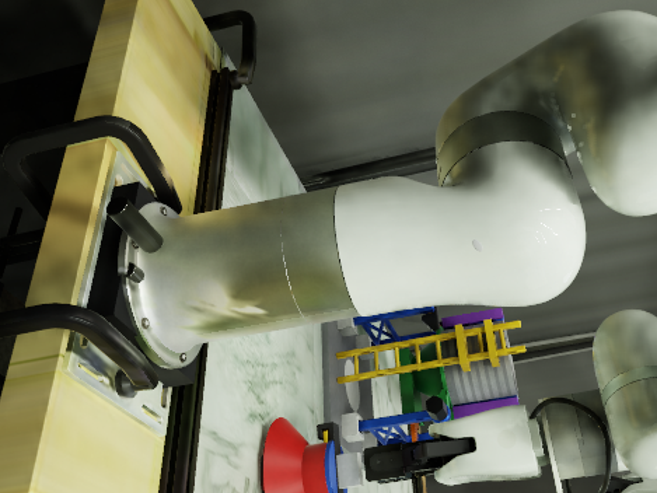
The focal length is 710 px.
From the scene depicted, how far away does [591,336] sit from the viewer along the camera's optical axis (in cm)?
178.1

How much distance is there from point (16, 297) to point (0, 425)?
4.043 ft

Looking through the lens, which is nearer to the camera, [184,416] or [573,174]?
[184,416]

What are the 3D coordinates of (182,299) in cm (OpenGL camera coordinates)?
(-9.9, -3.6, -50.5)

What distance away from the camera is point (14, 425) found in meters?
0.447

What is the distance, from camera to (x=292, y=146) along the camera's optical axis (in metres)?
1.199

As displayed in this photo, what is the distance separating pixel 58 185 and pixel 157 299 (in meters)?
0.125

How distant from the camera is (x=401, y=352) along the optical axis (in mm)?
1032

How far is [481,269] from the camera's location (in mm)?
456

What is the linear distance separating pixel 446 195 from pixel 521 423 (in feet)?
0.986

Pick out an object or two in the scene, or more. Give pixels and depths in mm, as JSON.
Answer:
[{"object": "roof", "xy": [290, 478], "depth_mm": 715}, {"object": "trestle", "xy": [385, 422], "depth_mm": 963}, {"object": "ladder", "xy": [406, 369], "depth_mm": 964}]

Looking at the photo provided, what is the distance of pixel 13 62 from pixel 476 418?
2.641ft

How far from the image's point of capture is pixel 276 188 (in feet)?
3.075

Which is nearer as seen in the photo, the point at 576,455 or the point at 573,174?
the point at 576,455

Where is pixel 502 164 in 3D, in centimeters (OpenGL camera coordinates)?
(11.6, 5.5, -46.7)

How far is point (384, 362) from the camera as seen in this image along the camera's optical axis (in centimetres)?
137.4

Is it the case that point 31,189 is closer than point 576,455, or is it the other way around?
point 31,189

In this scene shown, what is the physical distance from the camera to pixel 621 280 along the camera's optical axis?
1.593m
